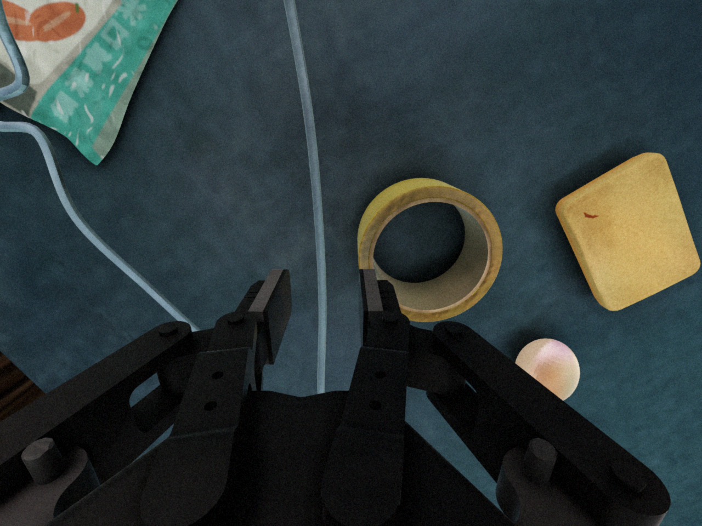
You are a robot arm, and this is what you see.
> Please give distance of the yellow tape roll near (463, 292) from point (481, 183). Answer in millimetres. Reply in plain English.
My estimate is 91 mm.
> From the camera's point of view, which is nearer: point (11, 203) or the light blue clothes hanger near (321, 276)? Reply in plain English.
Closer: the light blue clothes hanger near (321, 276)
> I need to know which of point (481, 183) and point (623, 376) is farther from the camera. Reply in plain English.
Looks like point (623, 376).
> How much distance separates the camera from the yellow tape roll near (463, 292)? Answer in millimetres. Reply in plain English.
About 257 mm from the camera.
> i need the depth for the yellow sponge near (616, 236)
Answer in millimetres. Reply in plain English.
261 mm.
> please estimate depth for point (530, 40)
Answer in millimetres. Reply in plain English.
The depth is 242 mm.
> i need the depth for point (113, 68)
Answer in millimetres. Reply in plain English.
Depth: 235 mm.
